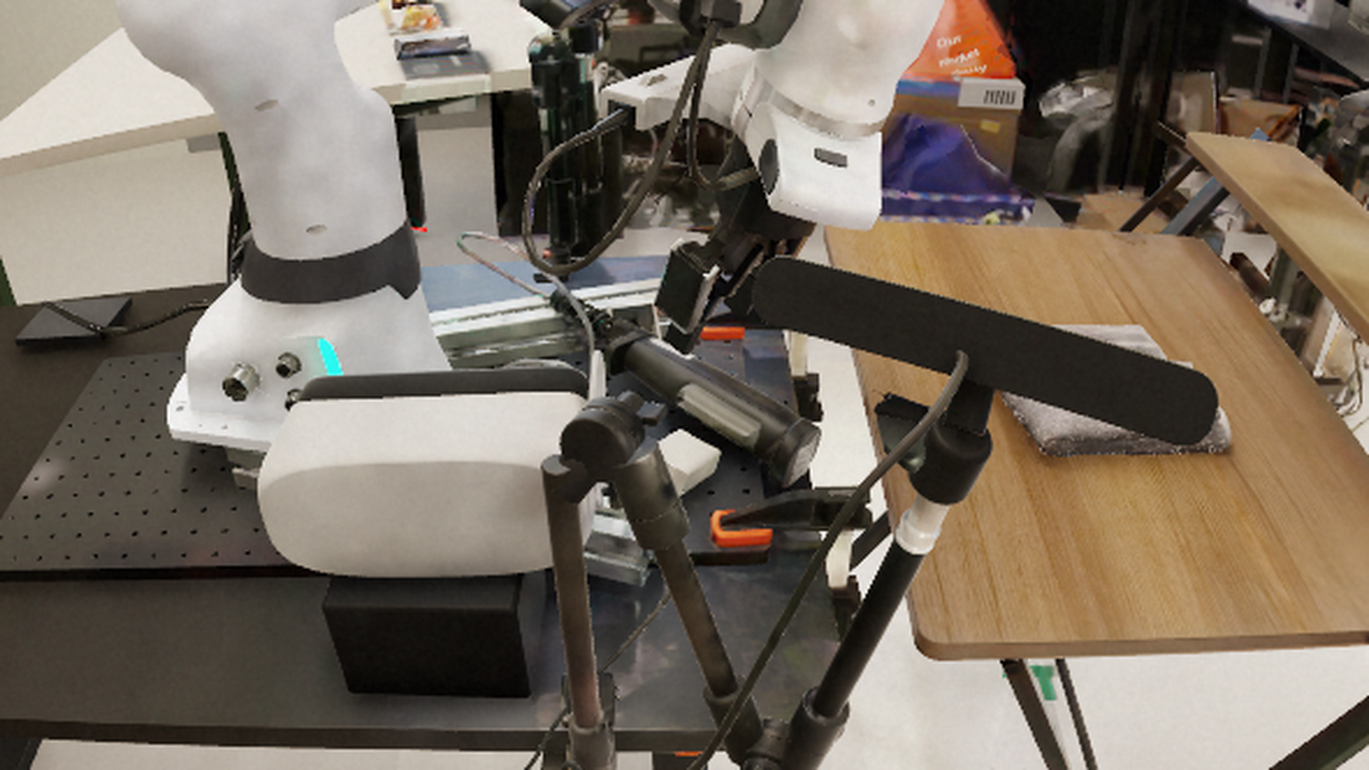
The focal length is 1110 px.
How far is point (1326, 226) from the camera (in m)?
0.88
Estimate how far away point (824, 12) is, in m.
0.55
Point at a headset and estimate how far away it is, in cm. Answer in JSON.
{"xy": [393, 497], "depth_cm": 58.4}
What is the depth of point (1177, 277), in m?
1.06
